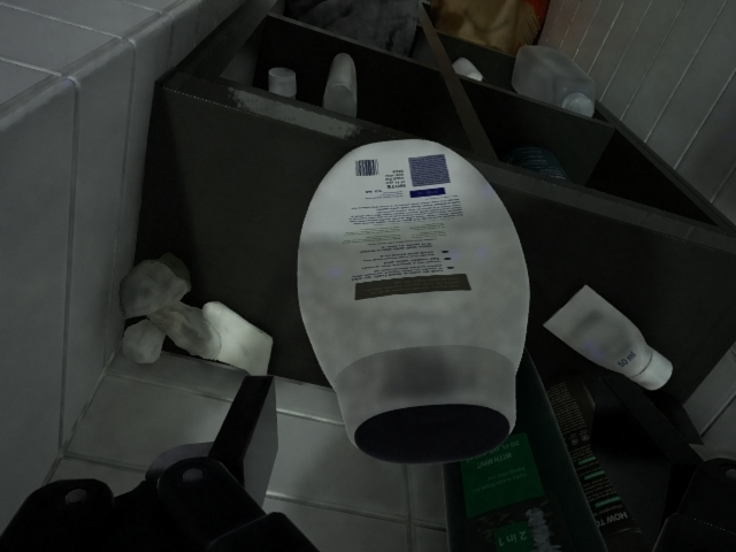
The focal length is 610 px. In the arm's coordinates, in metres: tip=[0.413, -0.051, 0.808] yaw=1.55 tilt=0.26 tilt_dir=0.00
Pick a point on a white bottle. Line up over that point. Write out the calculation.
White bottle: at (365, 230)
Going straight down, the gripper lands: above the picture
Gap right in the picture ~ -0.017 m
Gap up in the picture ~ -0.030 m
Picture right, in the arm's axes = (cos(yaw), sin(yaw)) = (cos(1.55), sin(1.55)) = (0.021, 1.000)
Picture up, in the arm's axes = (-sin(yaw), cos(yaw)) = (-1.000, 0.021)
Move = gap right * picture right + gap up * picture up = -0.017 * (0.021, 1.000) + (-0.030) * (-1.000, 0.021) = (0.030, -0.018) m
Target = tip + move = (0.413, -0.051) + (0.030, -0.018) = (0.443, -0.069) m
Length of the move = sqrt(0.030**2 + (-0.018)**2) = 0.035 m
Already lined up (within 0.02 m)? 0.035 >= 0.02, so no
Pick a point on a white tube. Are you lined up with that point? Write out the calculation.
White tube: at (577, 319)
Going straight down, the gripper lands: above the picture
Gap right in the picture ~ 0.138 m
Gap up in the picture ~ -0.151 m
Picture right, in the arm's axes = (cos(yaw), sin(yaw)) = (cos(1.55), sin(1.55)) = (0.021, 1.000)
Picture up, in the arm's axes = (-sin(yaw), cos(yaw)) = (-1.000, 0.021)
Move = gap right * picture right + gap up * picture up = 0.138 * (0.021, 1.000) + (-0.151) * (-1.000, 0.021) = (0.154, 0.135) m
Target = tip + move = (0.413, -0.051) + (0.154, 0.135) = (0.567, 0.084) m
Length of the move = sqrt(0.154**2 + 0.135**2) = 0.205 m
Lined up (within 0.02 m)? 0.205 >= 0.02, so no
